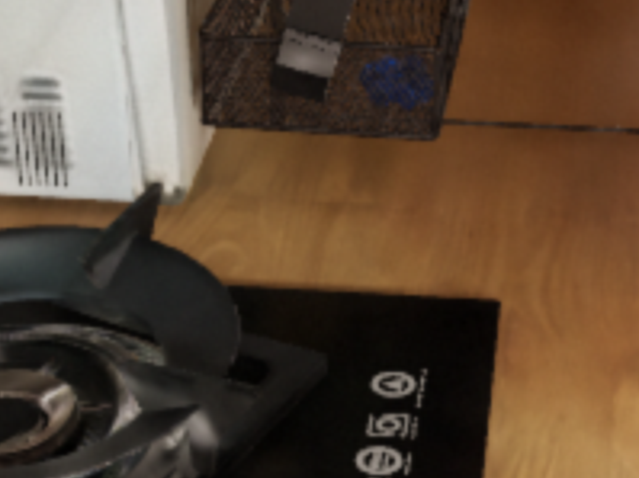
Prompt: Depth to the spot at <52, 36>, please.
Response: ~107.0 centimeters

Prompt: Is it the spot at <178, 178> or the spot at <181, 344> that's farther from the camera?
Response: The spot at <178, 178>

Prompt: Estimate the true distance between the spot at <52, 36> and the spot at <280, 8>.
Response: ~16.0 centimeters

Prompt: how far is it the spot at <14, 319> to the spot at <348, 370>
Response: ~19.6 centimeters

Prompt: Looking at this photo, what's the depth of the spot at <348, 370>?
Response: ~95.9 centimeters

